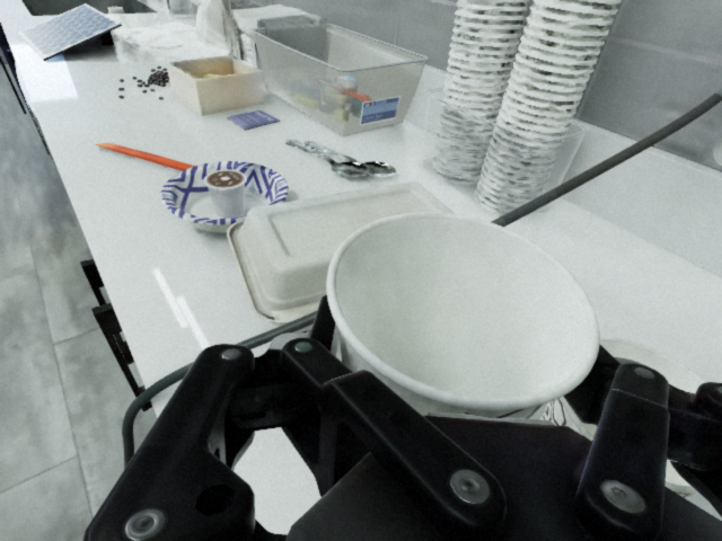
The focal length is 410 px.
Operator: how far forward along the tool axis is the coffee pod seen at [225, 194] relative to the finger tips
Robot: 330 millimetres
Operator: The coffee pod seen at [225, 194] - right of the hand or not?
Robot: No
